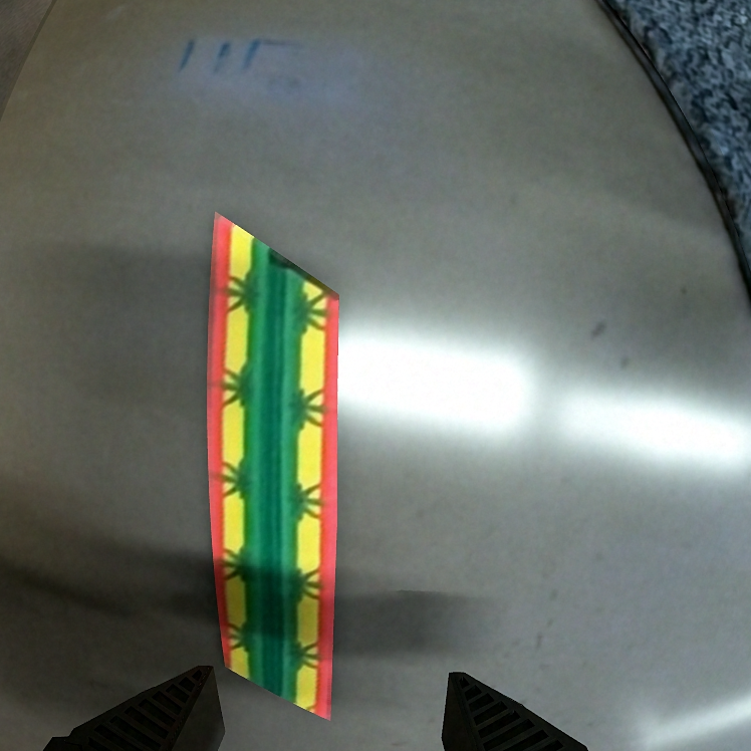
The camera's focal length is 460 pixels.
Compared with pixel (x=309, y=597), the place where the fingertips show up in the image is lower.
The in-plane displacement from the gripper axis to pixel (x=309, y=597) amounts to 0.011 meters left and 0.010 meters up.
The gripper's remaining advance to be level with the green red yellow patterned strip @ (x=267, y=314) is 0.046 meters.
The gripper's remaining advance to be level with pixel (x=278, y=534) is 0.046 meters.
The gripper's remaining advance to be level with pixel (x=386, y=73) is 0.048 meters.
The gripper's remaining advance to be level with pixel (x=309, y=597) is 0.046 meters.
